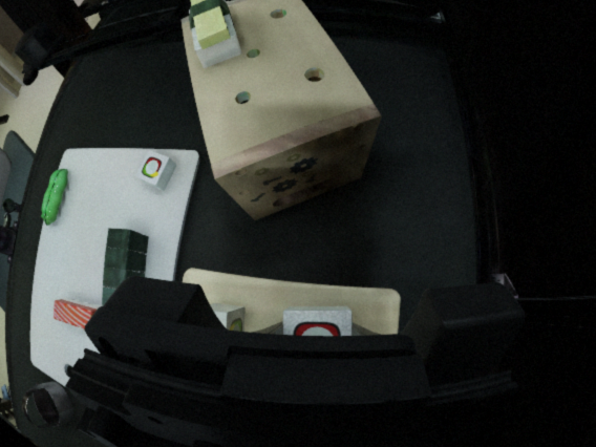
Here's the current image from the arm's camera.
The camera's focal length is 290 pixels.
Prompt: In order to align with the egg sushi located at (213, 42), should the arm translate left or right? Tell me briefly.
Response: The answer is left.

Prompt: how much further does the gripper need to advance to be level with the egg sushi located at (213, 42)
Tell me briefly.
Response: Approx. 11.7 cm.

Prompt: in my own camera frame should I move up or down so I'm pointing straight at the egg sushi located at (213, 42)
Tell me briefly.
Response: Up, in the camera frame.

